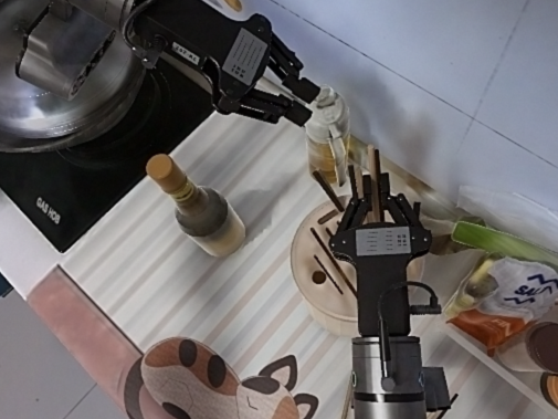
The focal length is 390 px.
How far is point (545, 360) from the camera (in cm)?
45.3
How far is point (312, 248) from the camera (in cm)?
44.8
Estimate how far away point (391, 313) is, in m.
0.320
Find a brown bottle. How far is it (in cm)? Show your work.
Location: (203, 217)
Endpoints: (176, 221), (210, 188)
Span in pixels = √((210 − 176)² + (221 − 188)²) = 47 px
True span ≈ 6.8 cm
Depth = focal length × true span / span in pixels = 390 × 6.8 / 47 = 56.4 cm
